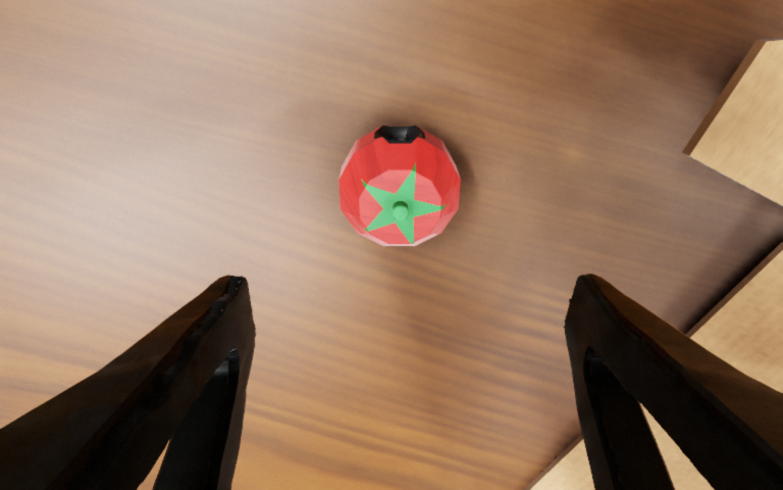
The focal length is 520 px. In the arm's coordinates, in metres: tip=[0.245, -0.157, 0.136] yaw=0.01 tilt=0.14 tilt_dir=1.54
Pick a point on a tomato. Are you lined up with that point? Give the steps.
Tomato: at (382, 207)
Spot straight below the gripper: (403, 207)
Gap right in the picture ≈ -0.006 m
Gap up in the picture ≈ -0.002 m
Picture right, in the arm's axes = (cos(yaw), sin(yaw)) = (cos(0.01), sin(0.01)) = (1.000, 0.010)
Picture up, in the arm's axes = (-sin(yaw), cos(yaw)) = (-0.010, 1.000)
Move = gap right × picture right + gap up × picture up = -0.006 × (1.000, 0.010) + (-0.002) × (-0.010, 1.000) = (-0.006, -0.002) m
New position = tip + move = (0.245, -0.157) + (-0.006, -0.002) = (0.239, -0.159) m
Distance to move = √((-0.006)² + (-0.002)²) = 0.006 m
Lined up (within 0.02 m)? 0.006 < 0.02, so yes
